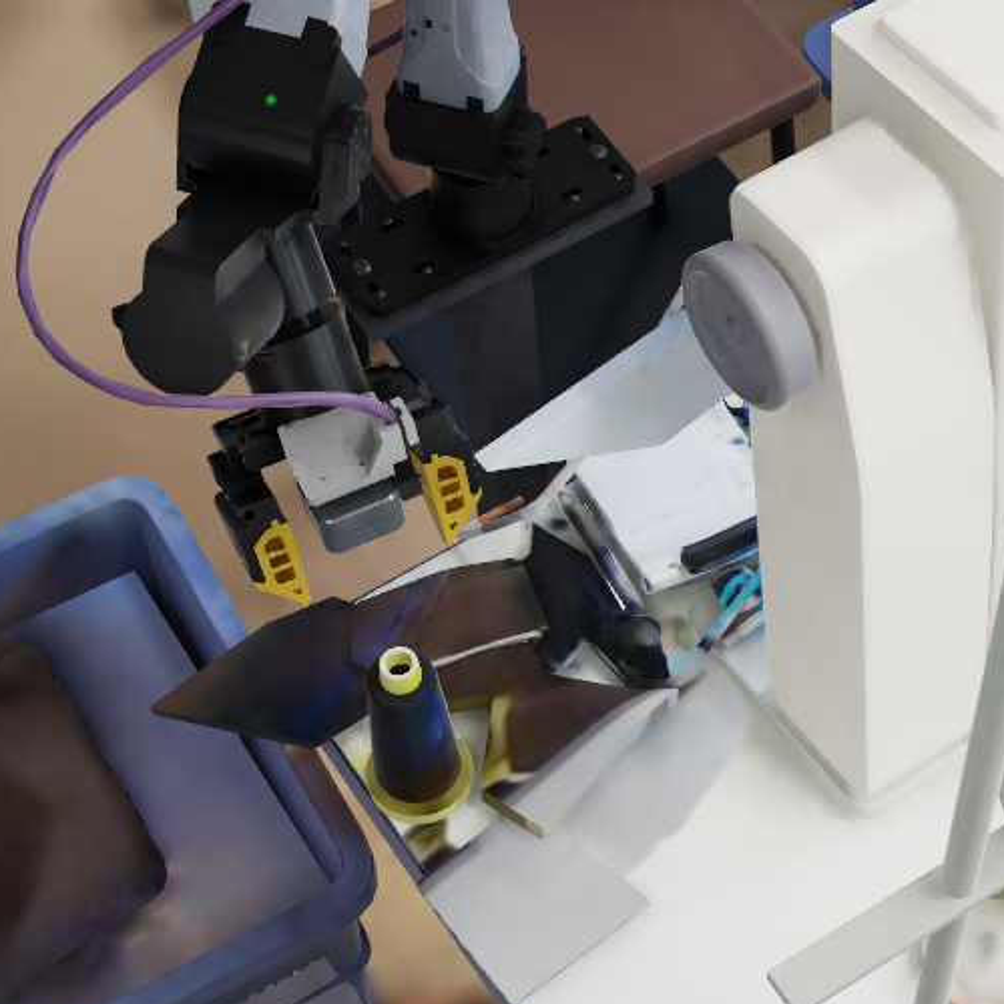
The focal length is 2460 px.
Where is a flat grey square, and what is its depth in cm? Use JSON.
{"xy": [525, 924], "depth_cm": 133.6}
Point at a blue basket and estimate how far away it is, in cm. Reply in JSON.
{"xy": [298, 790], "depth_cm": 159.2}
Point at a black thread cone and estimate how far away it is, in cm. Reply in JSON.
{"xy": [404, 770], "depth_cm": 133.3}
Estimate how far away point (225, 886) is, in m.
1.630
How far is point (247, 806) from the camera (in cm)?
166.0
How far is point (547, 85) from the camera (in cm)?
203.0
